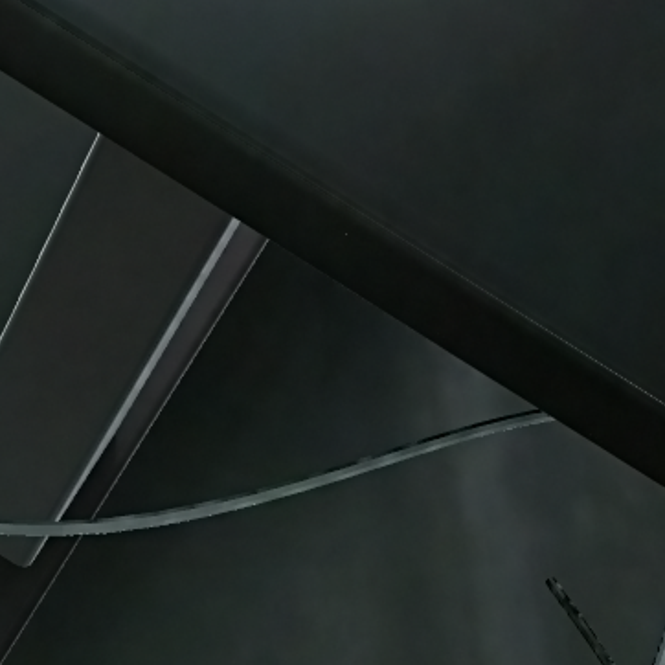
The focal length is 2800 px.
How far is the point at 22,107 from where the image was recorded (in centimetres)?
131.0

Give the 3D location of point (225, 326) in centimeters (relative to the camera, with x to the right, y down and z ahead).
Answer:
(-5.0, -0.3, 129.1)

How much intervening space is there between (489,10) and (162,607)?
2.653 feet

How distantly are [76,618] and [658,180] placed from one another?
0.80 metres

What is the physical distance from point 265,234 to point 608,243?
0.05 m

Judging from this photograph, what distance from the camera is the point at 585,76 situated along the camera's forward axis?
0.43 metres

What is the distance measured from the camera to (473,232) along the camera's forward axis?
1.347ft

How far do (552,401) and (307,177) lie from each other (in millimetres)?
51

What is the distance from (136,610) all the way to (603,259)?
815 millimetres

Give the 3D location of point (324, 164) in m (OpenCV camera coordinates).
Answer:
(-0.001, -0.024, 0.408)

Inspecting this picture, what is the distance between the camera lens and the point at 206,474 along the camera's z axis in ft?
4.11

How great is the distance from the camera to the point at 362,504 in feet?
4.17

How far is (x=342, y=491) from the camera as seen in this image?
1.27 metres

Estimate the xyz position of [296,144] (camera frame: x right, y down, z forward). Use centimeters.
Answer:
(-0.5, -2.7, 40.8)

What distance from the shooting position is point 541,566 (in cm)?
128.6

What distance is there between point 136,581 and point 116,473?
0.291ft

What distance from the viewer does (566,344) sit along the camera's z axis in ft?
1.34

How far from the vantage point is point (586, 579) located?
4.236 ft
